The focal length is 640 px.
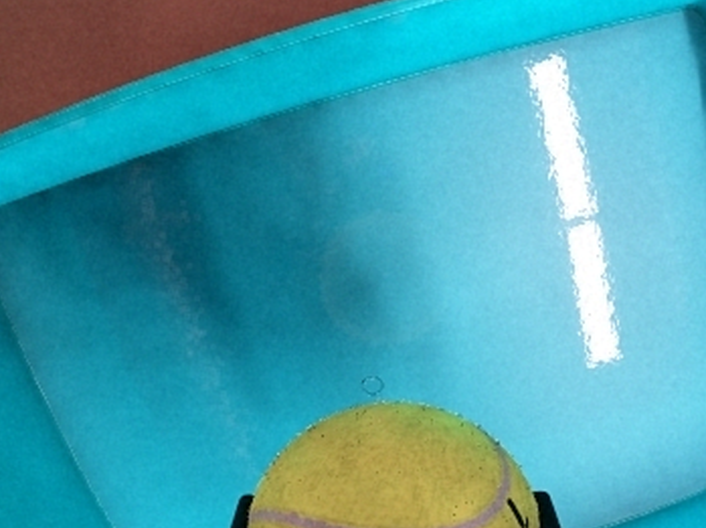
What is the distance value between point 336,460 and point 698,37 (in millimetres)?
186

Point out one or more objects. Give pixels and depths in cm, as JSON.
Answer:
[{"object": "tennis ball", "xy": [397, 486], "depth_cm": 11.7}]

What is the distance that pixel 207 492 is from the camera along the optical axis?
0.844 feet

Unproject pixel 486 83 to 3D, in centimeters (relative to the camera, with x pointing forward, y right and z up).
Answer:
(20.4, 4.4, 5.9)

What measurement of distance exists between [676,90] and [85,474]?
284 millimetres

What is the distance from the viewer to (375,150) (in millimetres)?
212

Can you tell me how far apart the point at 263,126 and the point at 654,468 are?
8.33 inches

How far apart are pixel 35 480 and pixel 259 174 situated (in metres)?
0.15

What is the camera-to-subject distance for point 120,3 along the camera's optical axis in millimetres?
302

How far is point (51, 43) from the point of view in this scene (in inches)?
12.18

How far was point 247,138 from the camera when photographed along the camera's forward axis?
21.3 cm

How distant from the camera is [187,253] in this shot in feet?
0.74

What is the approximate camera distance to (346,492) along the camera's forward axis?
0.12m

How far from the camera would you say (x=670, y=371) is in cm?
23.3

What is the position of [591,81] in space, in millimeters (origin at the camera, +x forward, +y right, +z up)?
(202, 81, 61)
